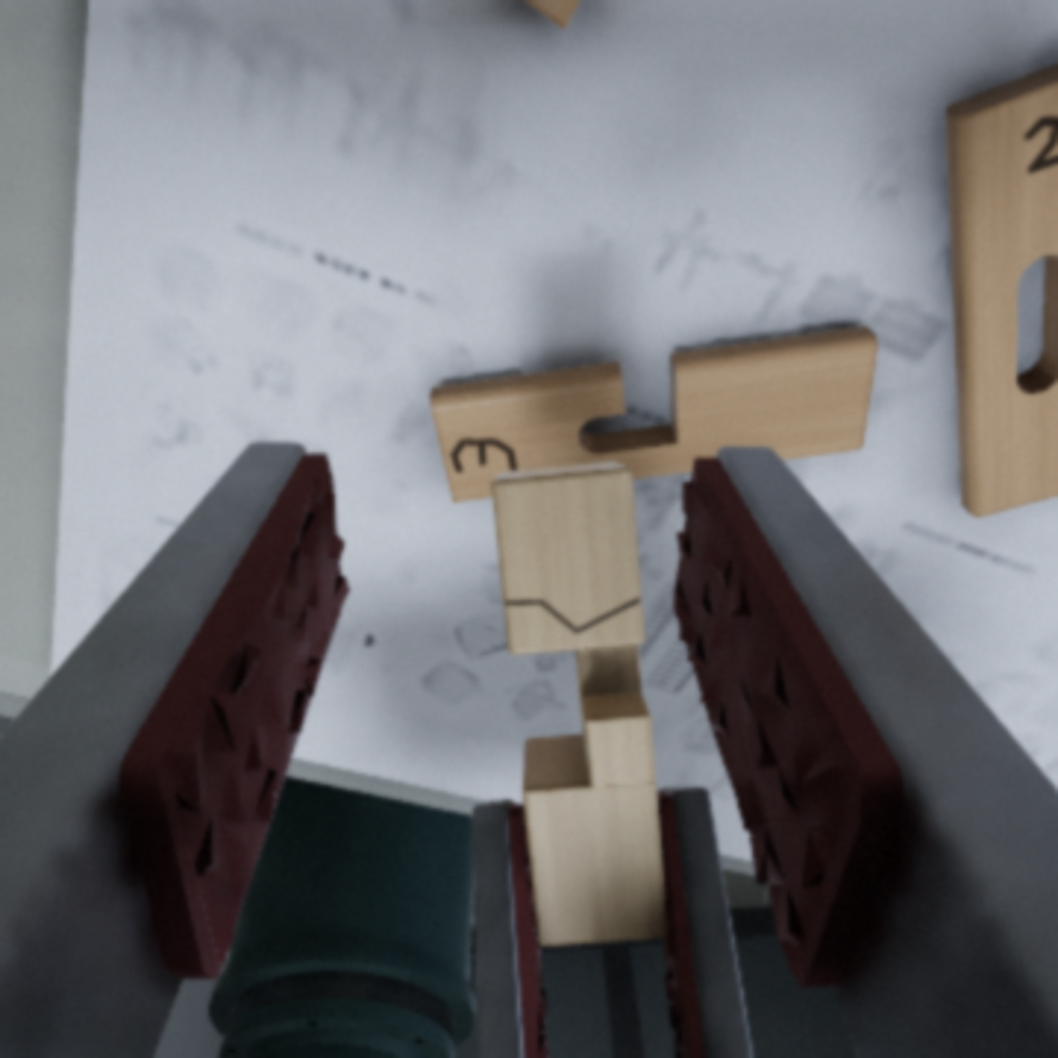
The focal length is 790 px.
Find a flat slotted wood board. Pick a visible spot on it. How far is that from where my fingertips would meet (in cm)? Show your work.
Where the fingertips would meet: at (509, 531), depth ≈ 7.6 cm
Flat slotted wood board: at (1050, 121), depth ≈ 13.6 cm
Ahead = object depth - fingertip depth = 13.6 - 7.6 = 6.0 cm
Right of the fingertips ≈ 9.3 cm
Down from the fingertips ≈ -7.0 cm
Straight-line distance = √(ahead² + right² + down²) = √(6.0² + 9.3² + (-7.0)²) = 13.1 cm
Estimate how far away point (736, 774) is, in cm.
5.7
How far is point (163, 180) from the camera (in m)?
0.15
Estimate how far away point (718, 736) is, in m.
0.06
